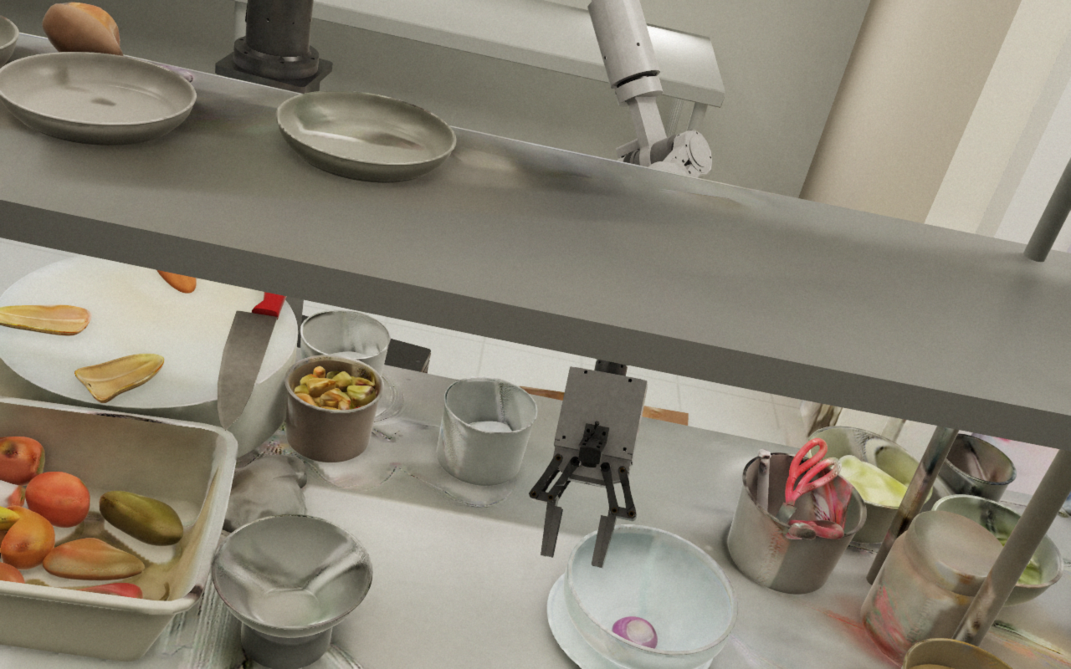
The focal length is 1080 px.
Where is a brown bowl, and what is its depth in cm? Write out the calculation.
Location: (335, 441)
Opposite edges: (334, 354), (334, 462)
Size in pixels = 462 - 354 = 108 px
Real size ~ 14.4 cm
Distance from the camera = focal length * real size / size in pixels = 1080 * 14.4 / 108 = 144.0 cm
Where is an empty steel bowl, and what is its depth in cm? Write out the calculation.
Location: (319, 579)
Opposite edges: (211, 576), (372, 576)
Size in pixels = 372 - 211 = 161 px
Real size ~ 15.6 cm
Distance from the camera = focal length * real size / size in pixels = 1080 * 15.6 / 161 = 104.6 cm
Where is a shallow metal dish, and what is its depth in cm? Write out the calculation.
Location: (319, 135)
Opposite edges: (277, 124), (452, 149)
Size in pixels = sqrt((452 - 277)**2 + (149 - 124)**2) = 177 px
Real size ~ 16.6 cm
Distance from the camera = focal length * real size / size in pixels = 1080 * 16.6 / 177 = 101.3 cm
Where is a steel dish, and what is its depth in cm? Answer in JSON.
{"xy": [120, 84], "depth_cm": 104.5}
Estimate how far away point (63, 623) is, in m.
1.019
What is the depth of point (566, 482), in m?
1.235
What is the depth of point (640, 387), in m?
1.222
